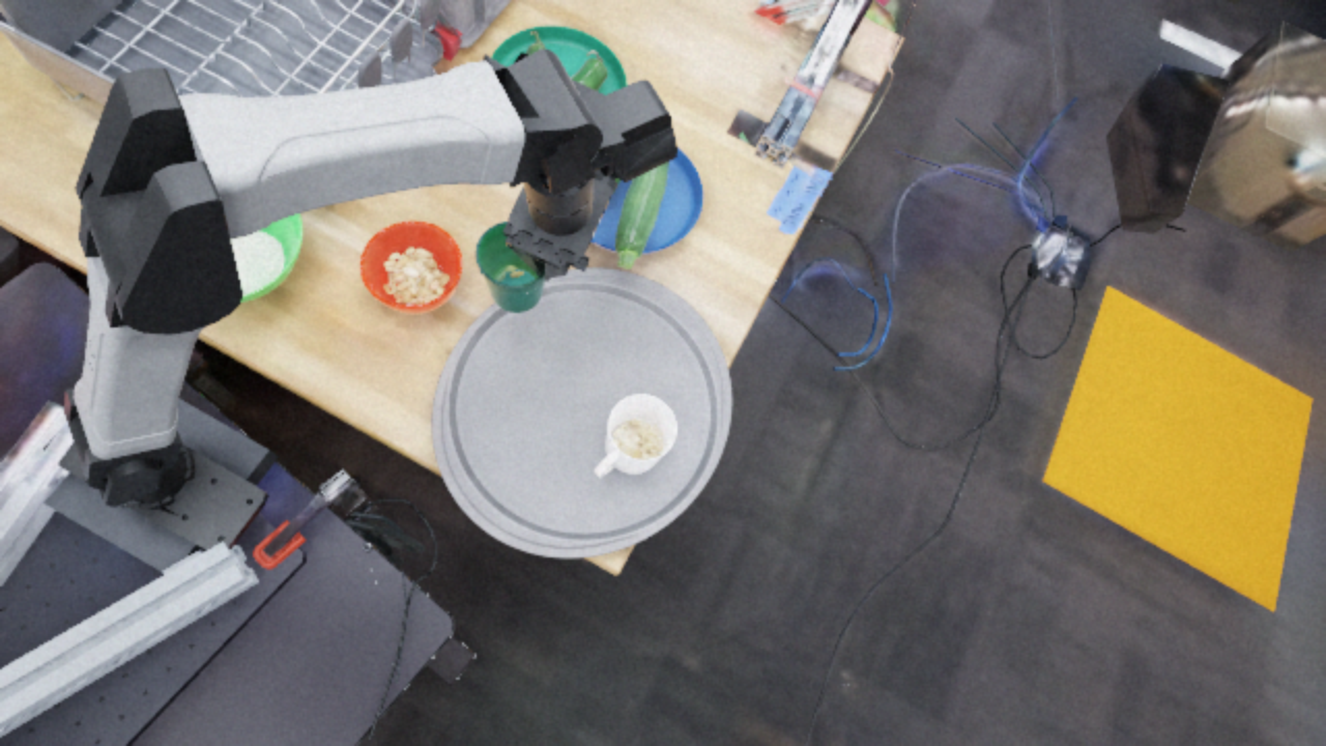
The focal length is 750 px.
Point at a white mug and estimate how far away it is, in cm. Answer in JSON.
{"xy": [645, 409], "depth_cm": 83.0}
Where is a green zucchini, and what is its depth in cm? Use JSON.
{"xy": [649, 195], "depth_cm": 92.2}
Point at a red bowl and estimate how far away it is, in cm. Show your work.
Location: (434, 239)
Edge pixels: (360, 267), (462, 267)
Apparent size = 462 - 360 = 102 px
Actual size: about 11.0 cm
Distance = focal length * actual size / apparent size = 750 * 11.0 / 102 = 80.9 cm
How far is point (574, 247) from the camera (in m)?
0.67
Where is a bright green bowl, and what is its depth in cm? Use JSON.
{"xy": [293, 231], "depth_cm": 84.9}
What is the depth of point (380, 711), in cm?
72.1
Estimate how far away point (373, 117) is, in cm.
43.8
